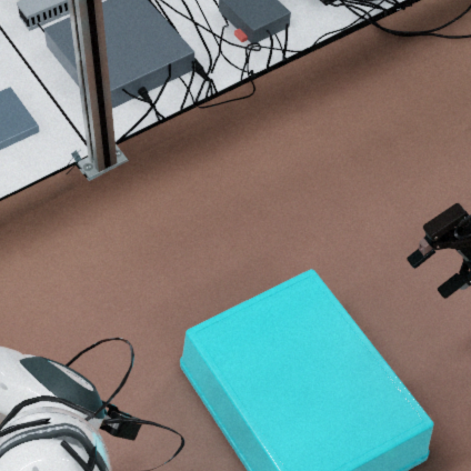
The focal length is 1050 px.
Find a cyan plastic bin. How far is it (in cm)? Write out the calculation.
Location: (300, 403)
Edges: (230, 444), (376, 350)
Span in pixels = √((376 − 230)² + (444 − 350)²) = 174 px
True span ≈ 25.5 cm
Depth = focal length × true span / span in pixels = 1050 × 25.5 / 174 = 153.9 cm
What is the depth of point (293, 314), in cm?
157.8
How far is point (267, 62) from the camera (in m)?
2.013
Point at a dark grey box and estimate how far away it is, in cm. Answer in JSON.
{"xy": [130, 18], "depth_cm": 205.8}
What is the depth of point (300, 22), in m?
2.094
